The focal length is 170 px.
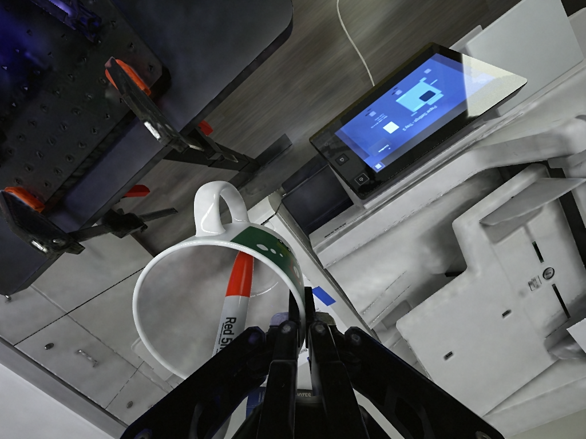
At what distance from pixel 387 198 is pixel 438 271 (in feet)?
0.577

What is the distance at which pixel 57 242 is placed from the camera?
0.213m

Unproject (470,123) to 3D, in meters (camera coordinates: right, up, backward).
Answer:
(0.272, 0.148, -0.261)

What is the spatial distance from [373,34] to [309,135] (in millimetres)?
724

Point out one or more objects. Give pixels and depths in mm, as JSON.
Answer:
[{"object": "drawer", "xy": [84, 364], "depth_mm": 784}]

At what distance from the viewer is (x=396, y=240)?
33.7 cm

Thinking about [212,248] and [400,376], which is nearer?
[400,376]

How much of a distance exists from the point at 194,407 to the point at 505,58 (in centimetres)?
57.7

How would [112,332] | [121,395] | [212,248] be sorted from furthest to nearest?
[112,332], [121,395], [212,248]

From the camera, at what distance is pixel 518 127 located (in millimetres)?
244

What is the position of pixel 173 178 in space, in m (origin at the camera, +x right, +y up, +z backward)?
(-0.914, 0.318, -1.301)

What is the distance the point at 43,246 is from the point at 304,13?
163.4 centimetres

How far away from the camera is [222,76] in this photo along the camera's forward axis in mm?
199

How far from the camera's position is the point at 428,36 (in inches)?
43.45

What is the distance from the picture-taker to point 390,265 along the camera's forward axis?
34.4 cm

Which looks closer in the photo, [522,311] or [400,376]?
[400,376]

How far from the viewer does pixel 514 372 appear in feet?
0.929

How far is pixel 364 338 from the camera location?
9.1 centimetres
